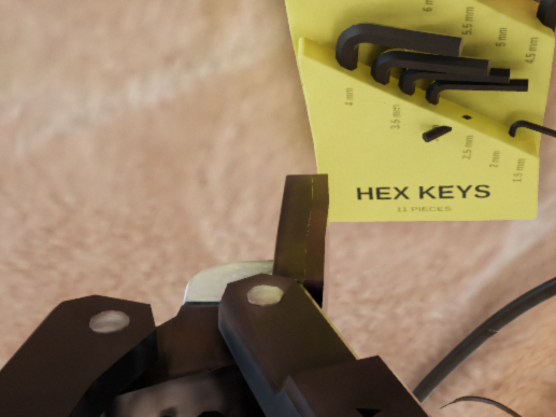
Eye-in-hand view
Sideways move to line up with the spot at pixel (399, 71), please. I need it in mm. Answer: left: 13 mm
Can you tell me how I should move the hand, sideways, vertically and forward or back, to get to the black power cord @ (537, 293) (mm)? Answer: right: 24 mm, down: 46 mm, forward: 52 mm
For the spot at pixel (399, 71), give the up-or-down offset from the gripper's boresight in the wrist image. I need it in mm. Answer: up: 19 mm
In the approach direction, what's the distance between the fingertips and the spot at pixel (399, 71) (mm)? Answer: 26 mm
